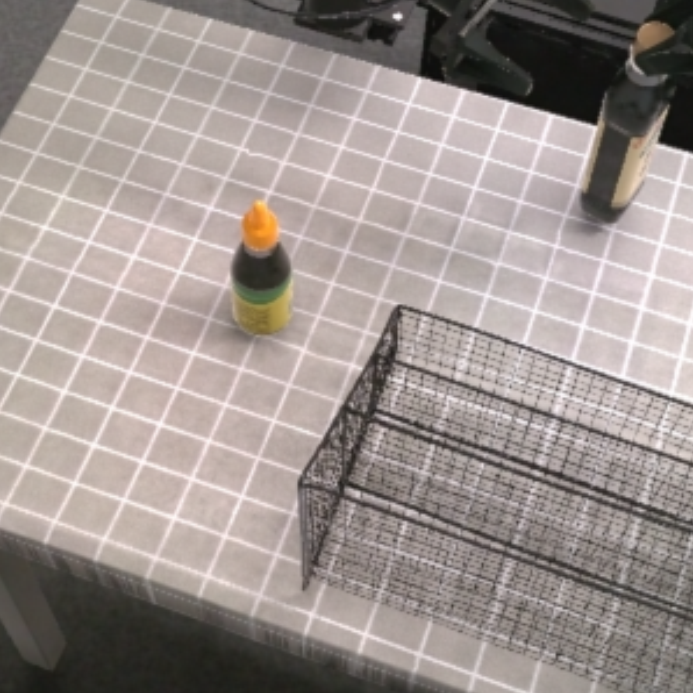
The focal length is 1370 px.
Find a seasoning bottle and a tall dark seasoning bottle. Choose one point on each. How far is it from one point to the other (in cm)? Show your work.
Seasoning bottle: at (261, 310), depth ≈ 123.5 cm
Tall dark seasoning bottle: at (636, 94), depth ≈ 116.6 cm
Gap in the image plane ≈ 37.0 cm
Depth gap = 123.5 - 116.6 = 6.9 cm
Distance = √(gap in the image plane² + depth gap²) = √(37.0² + 6.9²) = 37.6 cm
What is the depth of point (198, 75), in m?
1.44
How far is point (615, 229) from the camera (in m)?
1.35
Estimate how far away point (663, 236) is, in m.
1.35
